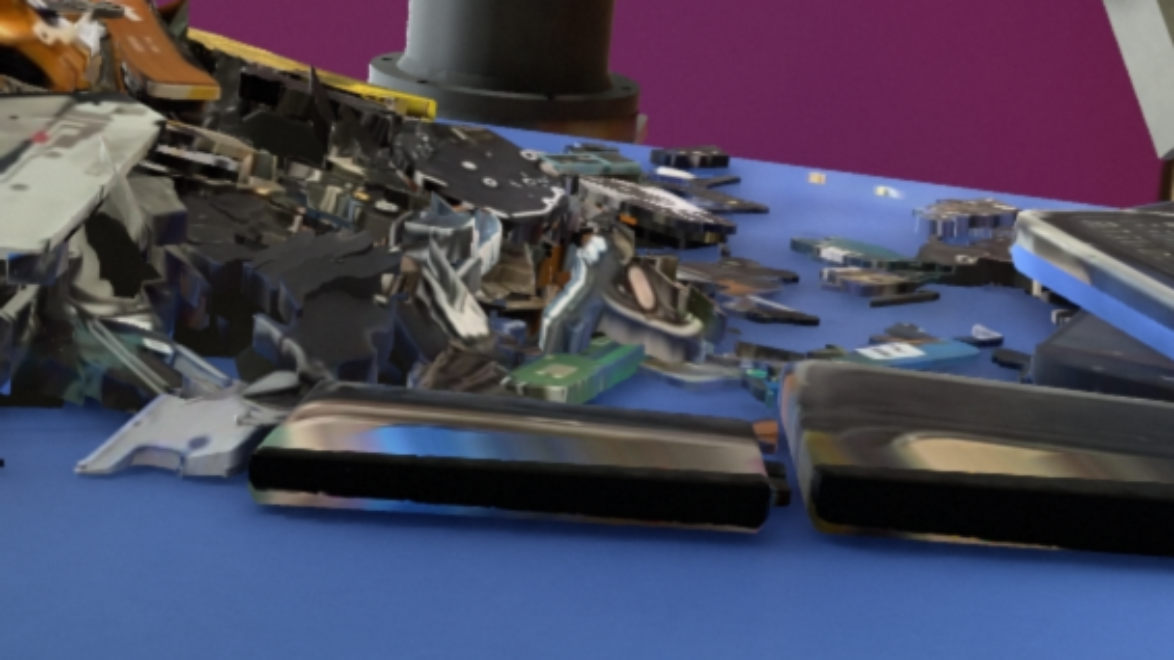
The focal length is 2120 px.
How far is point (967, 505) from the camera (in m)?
0.361
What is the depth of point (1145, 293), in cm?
47.2
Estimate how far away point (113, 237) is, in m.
0.417
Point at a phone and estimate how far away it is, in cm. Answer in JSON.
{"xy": [951, 463], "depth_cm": 37.0}
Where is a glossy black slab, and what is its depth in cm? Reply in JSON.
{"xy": [395, 457], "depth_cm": 34.7}
